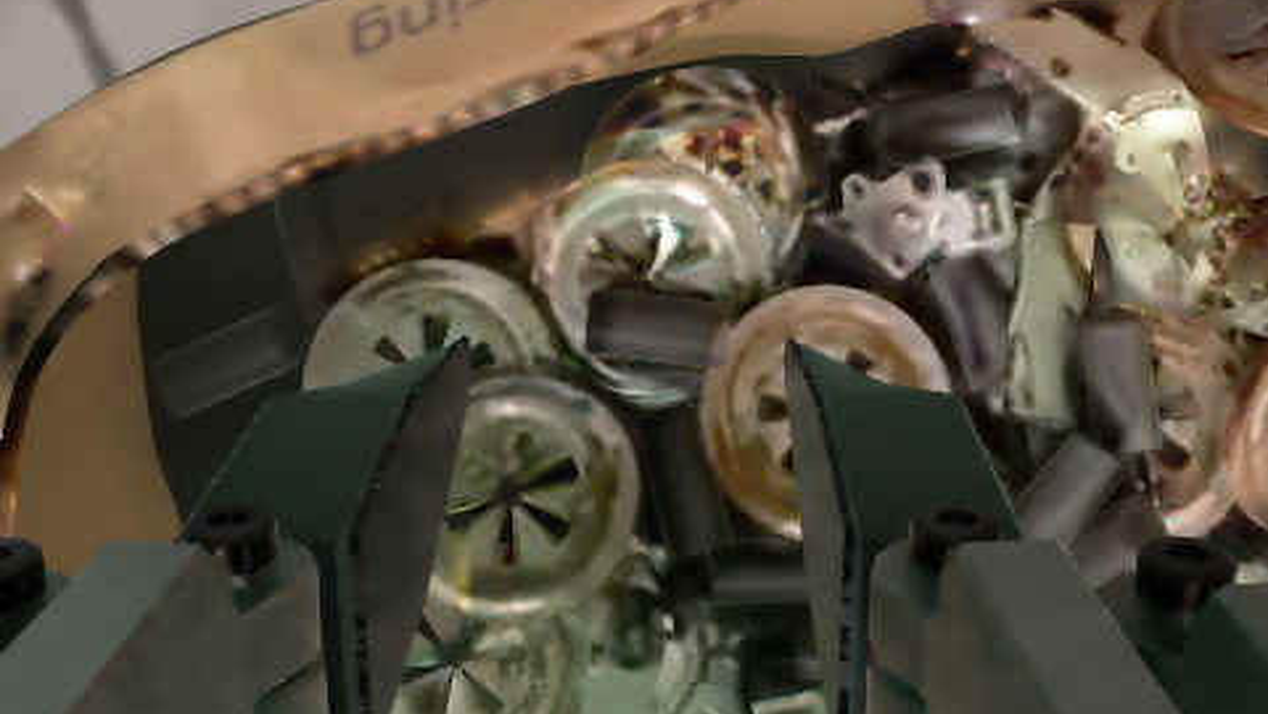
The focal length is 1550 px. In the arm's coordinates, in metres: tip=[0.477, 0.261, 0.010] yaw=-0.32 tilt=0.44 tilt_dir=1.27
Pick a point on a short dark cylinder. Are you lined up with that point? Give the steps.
Short dark cylinder: pixel (672, 337)
Spot straight below the gripper: (650, 404)
Error right in the image ≈ 0.003 m
Error up in the image ≈ 0.009 m
Image right, in the arm's axes = (cos(yaw), sin(yaw)) = (cos(-0.32), sin(-0.32)) = (0.949, -0.315)
Image up, in the arm's axes = (-sin(yaw), cos(yaw)) = (0.315, 0.949)
Move = error right * image right + error up * image up = 0.003 * (0.949, -0.315) + 0.009 * (0.315, 0.949) = (0.006, 0.008) m
Goal = tip + move = (0.477, 0.261) + (0.006, 0.008) = (0.483, 0.269) m
Length of the move = sqrt(0.006^2 + 0.008^2) = 0.010 m
Lined up (within 0.02 m)? 0.010 < 0.02, so yes
